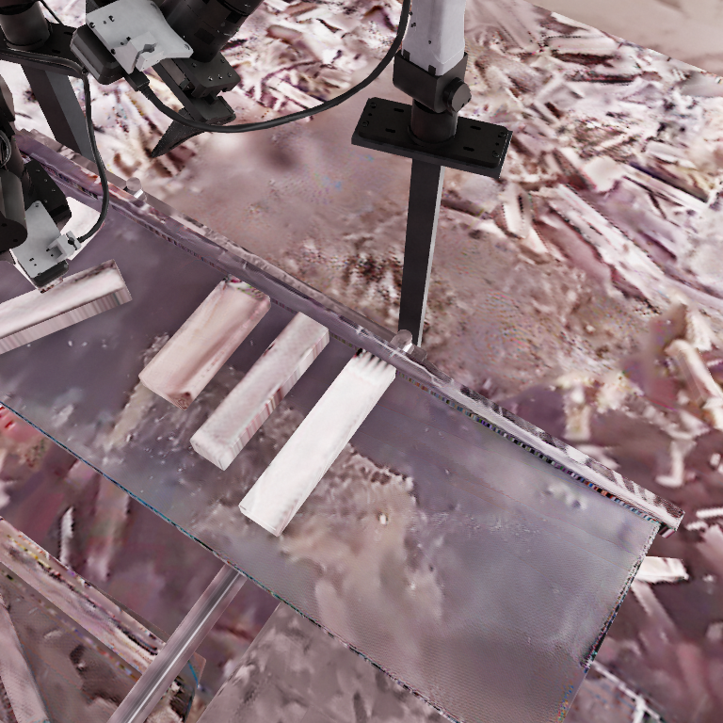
Which is closer to where the photo was taken from, the surface at column 452, row 133 or the surface at column 313, row 714?

The surface at column 313, row 714

Give me the direct distance from the wooden block @ column 232, row 314 to the wood offcut @ column 312, row 338. In cm, please.

10.2 cm

From the camera's point of view, is the surface at column 479, row 670 or the surface at column 388, row 425 farther away?

The surface at column 388, row 425

Range to the wood offcut @ column 312, row 338 in cm?

92.1 cm

Can you estimate how far the surface at column 50, row 196 is from the surface at column 313, row 714 in cm?

64.1 cm

Give the 3D distance separating the surface at column 388, row 425 and the surface at column 479, row 670. In cm, please.

27.4 cm

Does the wooden block @ column 232, row 314 lie beyond 44 cm of the camera?

Yes

camera to the surface at column 50, row 196 distance pls
In cm, please.

87.7 cm

